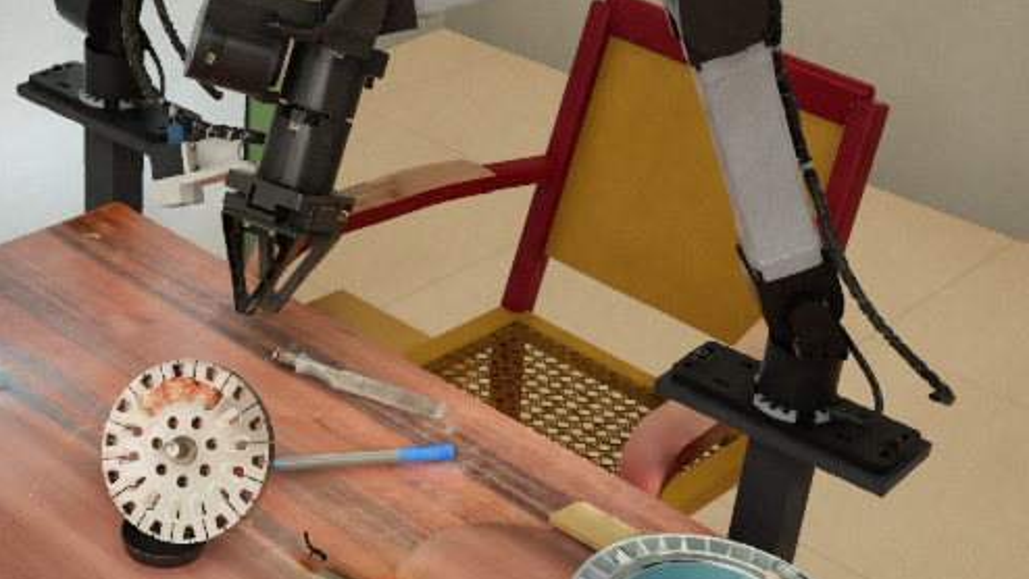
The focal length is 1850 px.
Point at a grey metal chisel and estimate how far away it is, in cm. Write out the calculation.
Location: (375, 390)
Opposite edges: (273, 355), (444, 416)
Size in pixels = √((444 - 273)² + (416 - 355)²) = 182 px
True size ≈ 15.5 cm
Distance from the camera = focal length × true size / size in pixels = 1850 × 15.5 / 182 = 157.6 cm
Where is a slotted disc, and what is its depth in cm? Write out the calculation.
Location: (182, 455)
Opposite edges: (188, 360), (188, 543)
Size in pixels = 543 - 360 = 183 px
True size ≈ 12.8 cm
Distance from the camera = focal length × true size / size in pixels = 1850 × 12.8 / 183 = 129.4 cm
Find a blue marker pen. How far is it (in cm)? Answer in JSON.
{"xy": [330, 461], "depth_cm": 140.1}
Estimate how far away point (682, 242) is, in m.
2.064
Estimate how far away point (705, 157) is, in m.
2.031
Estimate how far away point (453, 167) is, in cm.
210.0
